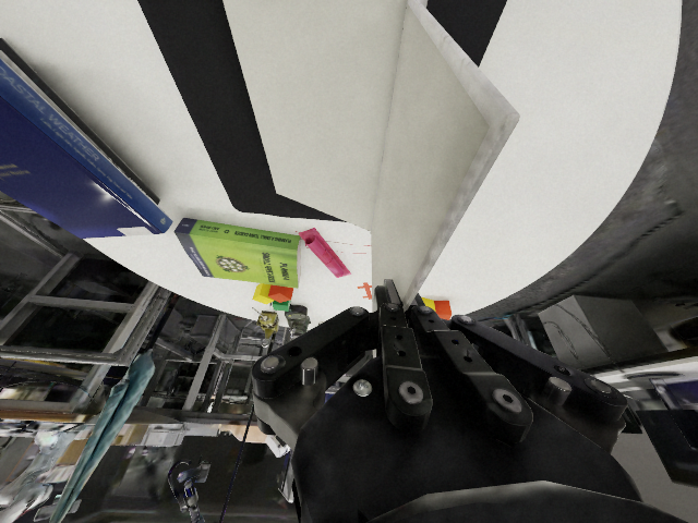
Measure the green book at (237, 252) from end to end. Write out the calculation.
True size ≈ 26.3 cm
Edge pixels: (181, 244), (300, 263)
Apparent size = √((300 − 181)² + (263 − 244)²) = 121 px
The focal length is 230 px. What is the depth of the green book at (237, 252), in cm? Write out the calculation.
Distance from the camera = focal length × true size ÷ apparent size = 230 × 26.3 ÷ 121 = 50.0 cm
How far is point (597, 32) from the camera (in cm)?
24.0
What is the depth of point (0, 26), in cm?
26.0
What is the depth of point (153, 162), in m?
0.39
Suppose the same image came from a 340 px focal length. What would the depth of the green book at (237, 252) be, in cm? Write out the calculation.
Distance from the camera = focal length × true size ÷ apparent size = 340 × 26.3 ÷ 121 = 73.9 cm
